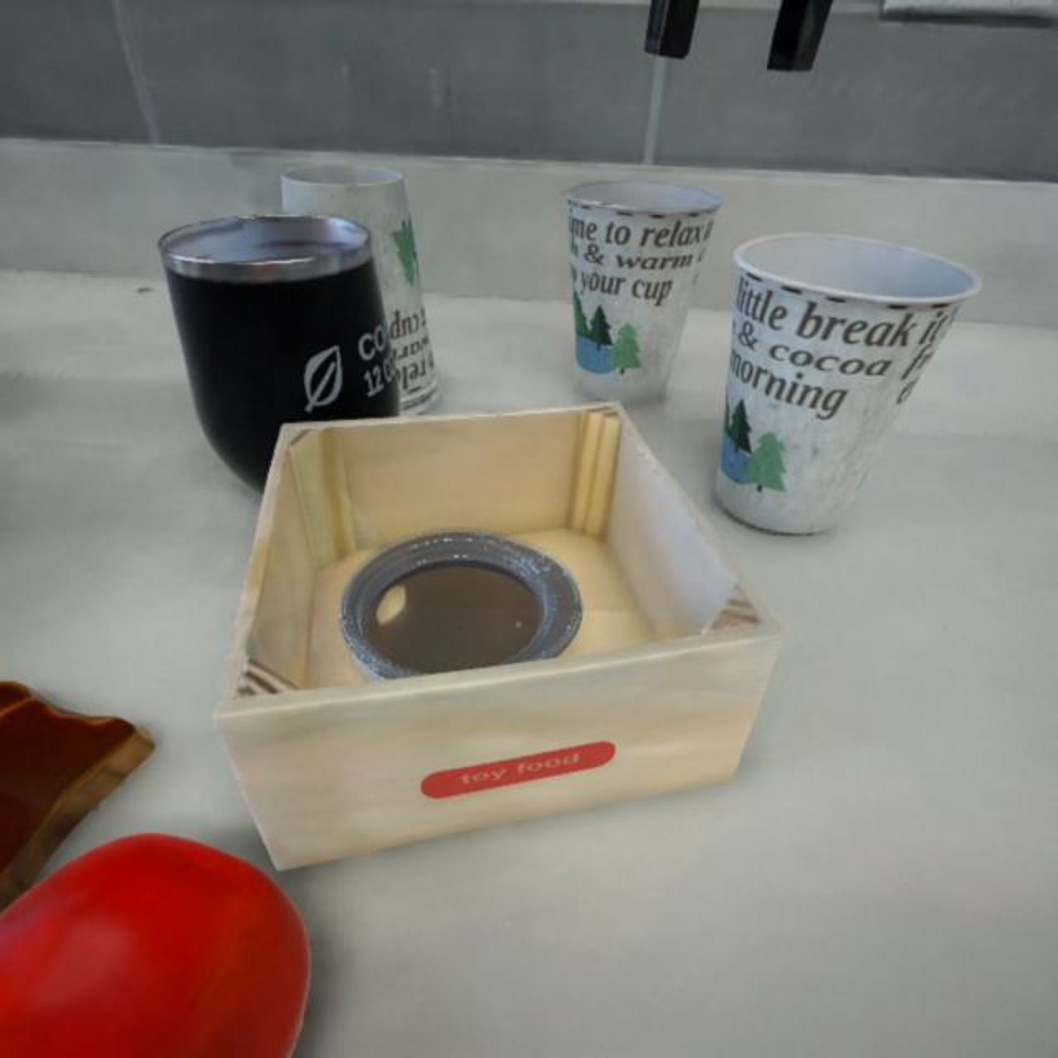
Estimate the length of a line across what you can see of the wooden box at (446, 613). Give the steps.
True span: about 13.3 cm
Edge pixels: (225, 658), (733, 557)
Span in pixels = sqrt((733 - 225)^2 + (658 - 557)^2) = 518 px
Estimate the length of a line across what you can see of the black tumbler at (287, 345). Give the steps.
True span: about 8.1 cm
Edge pixels: (187, 368), (386, 323)
Span in pixels = sqrt((386 - 187)^2 + (368 - 323)^2) = 204 px
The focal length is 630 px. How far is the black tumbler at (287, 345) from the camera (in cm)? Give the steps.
Depth = focal length * true span / span in pixels = 630 * 8.1 / 204 = 25.0 cm
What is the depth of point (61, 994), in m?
0.107
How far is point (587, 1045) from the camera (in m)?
0.141
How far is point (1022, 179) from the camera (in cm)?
48.7
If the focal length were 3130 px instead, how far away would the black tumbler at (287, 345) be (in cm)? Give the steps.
Depth = focal length * true span / span in pixels = 3130 * 8.1 / 204 = 124.3 cm
